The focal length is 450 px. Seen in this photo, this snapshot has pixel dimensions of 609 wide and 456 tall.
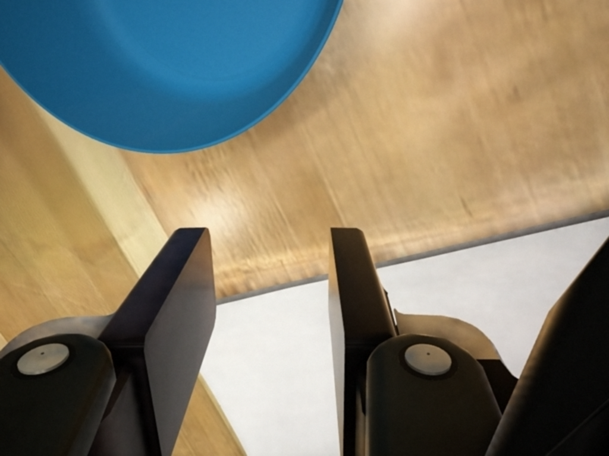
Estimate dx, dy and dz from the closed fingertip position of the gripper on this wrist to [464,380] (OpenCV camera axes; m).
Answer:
(0.022, 0.005, -0.049)

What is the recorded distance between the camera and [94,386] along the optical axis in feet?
0.140

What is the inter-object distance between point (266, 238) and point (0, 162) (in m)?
0.133

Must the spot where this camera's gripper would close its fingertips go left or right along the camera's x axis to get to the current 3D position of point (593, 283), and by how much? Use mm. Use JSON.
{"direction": "right", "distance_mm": 18}

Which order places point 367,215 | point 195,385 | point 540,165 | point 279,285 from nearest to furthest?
point 540,165
point 367,215
point 279,285
point 195,385

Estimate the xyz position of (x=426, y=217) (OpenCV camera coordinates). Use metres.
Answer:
(0.047, -0.004, 0.172)

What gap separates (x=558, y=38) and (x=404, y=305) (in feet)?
0.343

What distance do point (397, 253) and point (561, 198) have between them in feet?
0.202

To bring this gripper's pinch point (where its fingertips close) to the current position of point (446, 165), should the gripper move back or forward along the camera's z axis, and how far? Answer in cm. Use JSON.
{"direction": "forward", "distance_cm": 7.3}

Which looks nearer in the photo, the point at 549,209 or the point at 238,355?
the point at 549,209

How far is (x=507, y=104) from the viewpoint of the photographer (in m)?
0.152

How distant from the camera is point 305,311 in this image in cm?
18.7

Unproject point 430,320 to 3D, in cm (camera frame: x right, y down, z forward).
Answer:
(1.7, 1.3, 6.1)

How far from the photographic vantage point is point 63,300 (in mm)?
233

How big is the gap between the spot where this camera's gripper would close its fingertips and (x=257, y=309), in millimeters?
105

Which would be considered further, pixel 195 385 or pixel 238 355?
pixel 195 385

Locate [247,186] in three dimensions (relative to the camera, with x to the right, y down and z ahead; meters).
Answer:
(-0.023, -0.017, 0.185)

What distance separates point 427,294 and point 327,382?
6.4 cm

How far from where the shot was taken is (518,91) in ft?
0.490

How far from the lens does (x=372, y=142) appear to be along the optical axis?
167 mm

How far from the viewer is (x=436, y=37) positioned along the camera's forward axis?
0.150m

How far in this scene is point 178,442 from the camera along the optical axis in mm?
252

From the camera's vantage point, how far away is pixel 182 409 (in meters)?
0.069

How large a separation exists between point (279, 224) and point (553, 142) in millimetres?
106

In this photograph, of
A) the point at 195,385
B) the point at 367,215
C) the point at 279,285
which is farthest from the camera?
the point at 195,385

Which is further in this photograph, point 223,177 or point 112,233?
point 112,233

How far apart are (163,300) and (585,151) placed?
0.150 m
